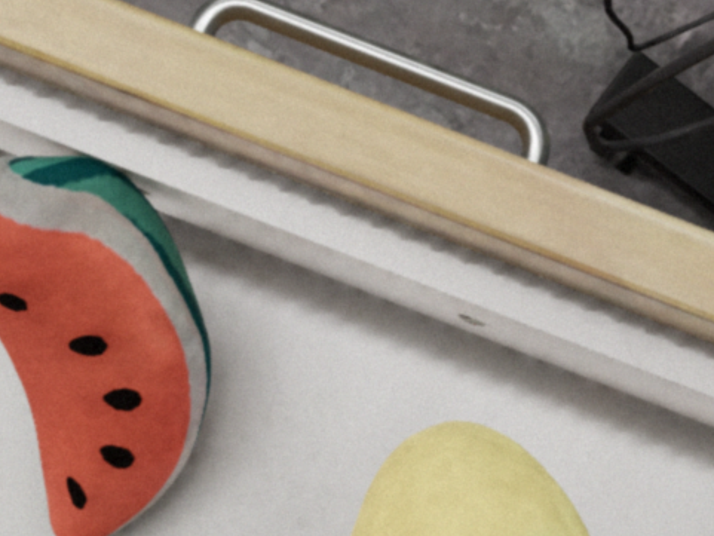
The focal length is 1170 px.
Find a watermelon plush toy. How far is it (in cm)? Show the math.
Position in the image: (48, 220)
Edges: (11, 362), (194, 291)
Apparent size = √((194 − 11)² + (362 − 291)²) = 196 px
Actual size ≈ 5.2 cm
Depth = focal length × actual size ÷ apparent size = 1170 × 5.2 ÷ 196 = 31.0 cm
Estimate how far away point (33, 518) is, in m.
0.382
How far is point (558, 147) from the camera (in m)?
1.093
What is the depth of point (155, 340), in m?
0.312
